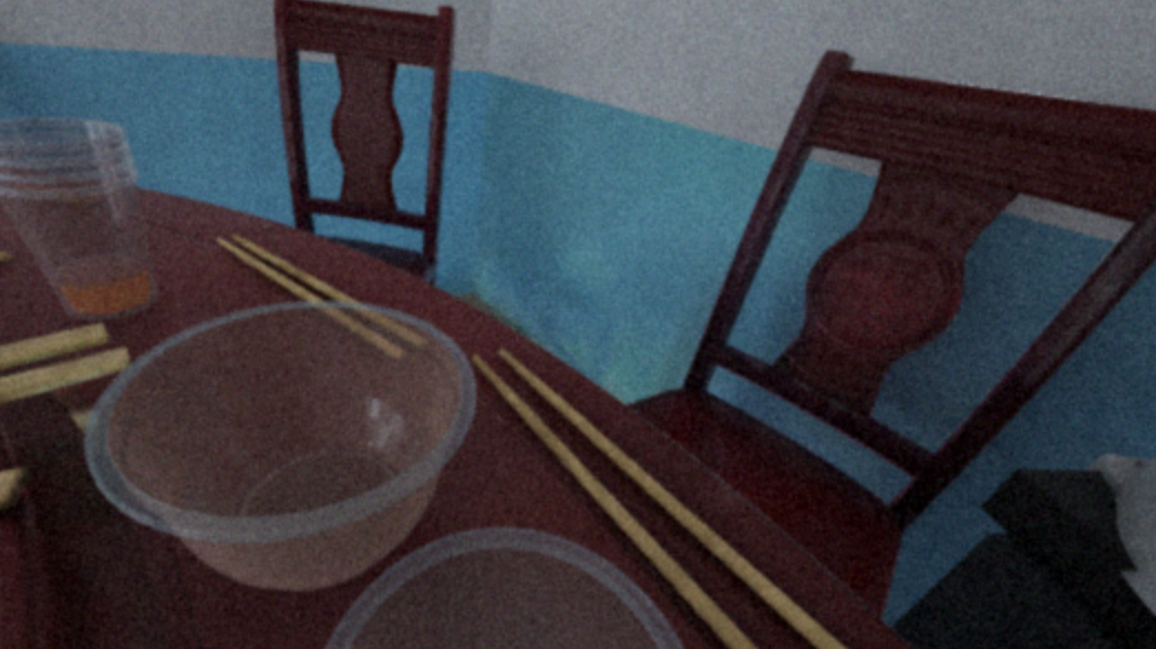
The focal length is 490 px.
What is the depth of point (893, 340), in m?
0.670
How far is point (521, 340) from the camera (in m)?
0.330
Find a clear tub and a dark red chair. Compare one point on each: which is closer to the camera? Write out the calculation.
Clear tub: at (273, 501), depth ~ 20.1 cm
Dark red chair: at (344, 27), depth ~ 106.8 cm
Depths: 20.1 < 106.8
Closer: clear tub
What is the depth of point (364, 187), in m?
1.215
